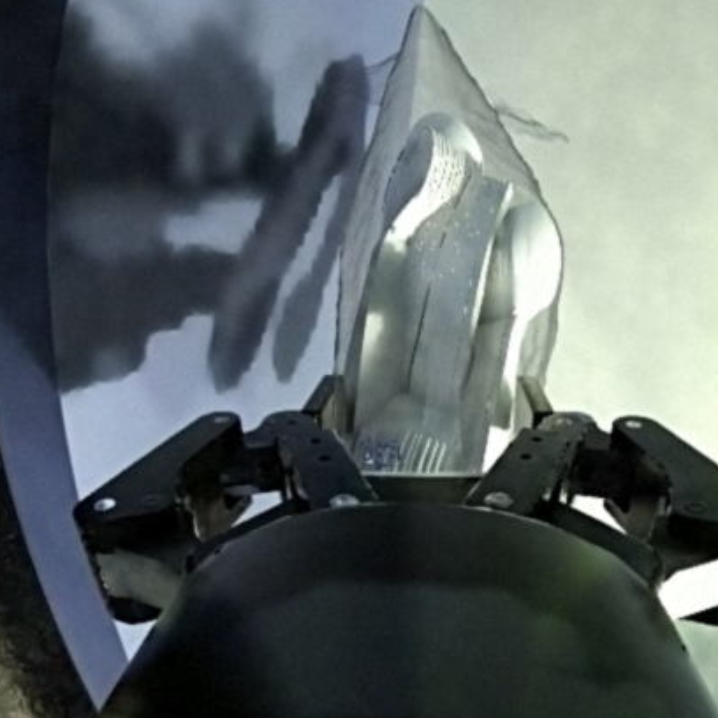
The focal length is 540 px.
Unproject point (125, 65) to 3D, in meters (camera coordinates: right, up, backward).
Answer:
(-0.075, 0.087, -0.138)

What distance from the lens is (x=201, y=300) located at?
20.1cm

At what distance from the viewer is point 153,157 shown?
16.1 centimetres

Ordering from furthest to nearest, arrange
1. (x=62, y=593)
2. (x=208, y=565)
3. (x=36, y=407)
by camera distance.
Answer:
(x=62, y=593) > (x=36, y=407) > (x=208, y=565)

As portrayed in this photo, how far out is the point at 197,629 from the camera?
4.3 centimetres

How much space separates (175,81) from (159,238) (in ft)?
0.176

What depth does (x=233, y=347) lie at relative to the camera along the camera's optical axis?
8.92 inches

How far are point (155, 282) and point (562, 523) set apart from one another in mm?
149

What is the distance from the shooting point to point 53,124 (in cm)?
12.3

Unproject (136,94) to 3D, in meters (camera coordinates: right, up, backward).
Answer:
(-0.073, 0.081, -0.146)

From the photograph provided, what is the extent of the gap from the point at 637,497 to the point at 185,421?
6.43 inches

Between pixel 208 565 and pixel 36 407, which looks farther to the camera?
pixel 36 407

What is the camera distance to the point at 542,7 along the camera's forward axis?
0.291 metres

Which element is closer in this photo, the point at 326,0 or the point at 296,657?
the point at 296,657

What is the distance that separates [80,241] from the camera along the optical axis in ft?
0.469

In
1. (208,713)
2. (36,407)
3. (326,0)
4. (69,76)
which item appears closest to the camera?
(208,713)

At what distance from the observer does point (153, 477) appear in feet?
0.360

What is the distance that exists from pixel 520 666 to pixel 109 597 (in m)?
0.095

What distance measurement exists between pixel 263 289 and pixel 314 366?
72mm

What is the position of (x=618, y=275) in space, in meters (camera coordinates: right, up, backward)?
(0.170, 0.054, -0.322)

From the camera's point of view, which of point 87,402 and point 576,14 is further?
point 576,14

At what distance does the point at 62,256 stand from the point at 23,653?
32.90 inches

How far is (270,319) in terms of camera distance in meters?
0.249
